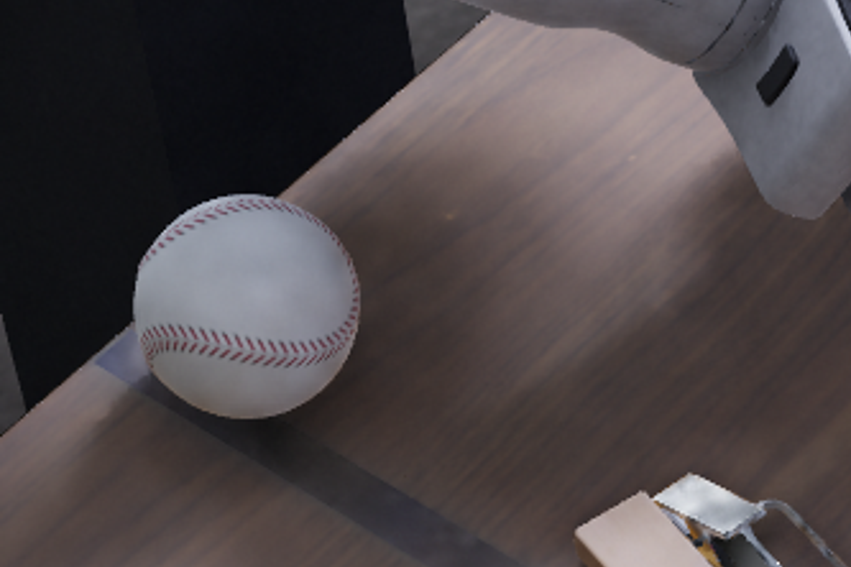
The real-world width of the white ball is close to 0.07 meters.
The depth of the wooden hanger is 1.60 meters.
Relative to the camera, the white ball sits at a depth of 1.61 meters.
